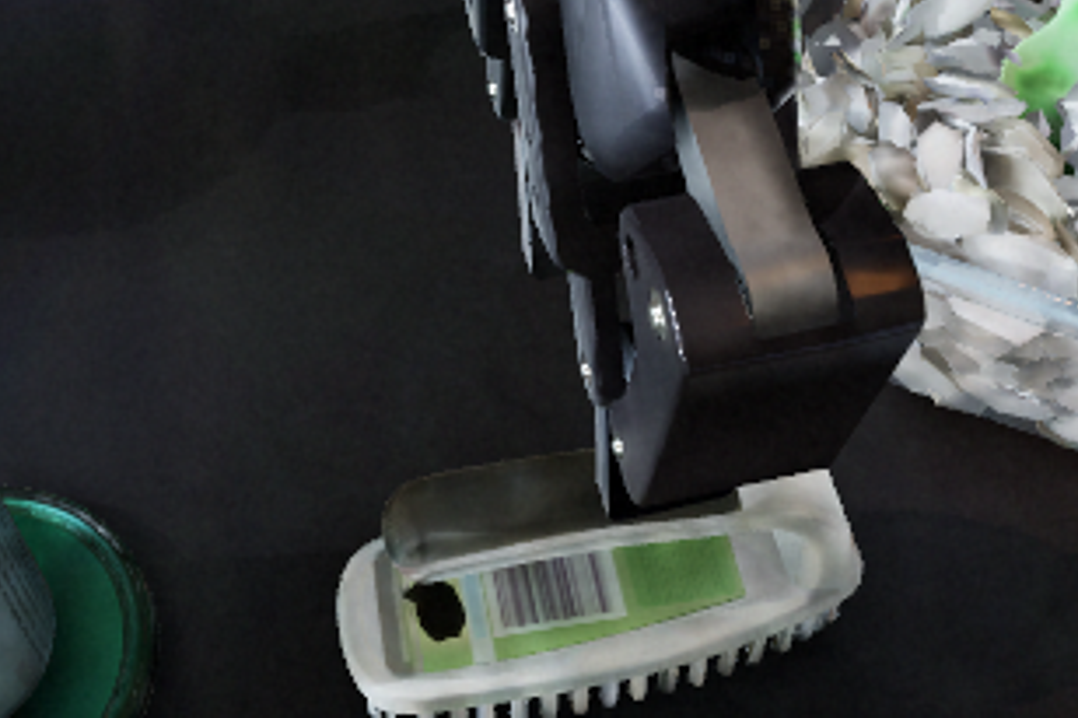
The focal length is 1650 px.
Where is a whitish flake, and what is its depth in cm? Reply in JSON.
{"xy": [950, 1], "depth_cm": 41.6}
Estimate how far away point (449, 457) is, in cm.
39.2
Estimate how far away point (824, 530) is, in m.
0.311
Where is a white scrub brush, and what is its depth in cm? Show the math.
Location: (754, 565)
Edge pixels: (339, 616), (853, 542)
Size in pixels = √((853 - 339)² + (616 - 542)²) = 519 px
Actual size ≈ 10.2 cm
Distance = focal length × actual size / size in pixels = 1650 × 10.2 / 519 = 32.4 cm
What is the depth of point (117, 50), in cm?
50.3
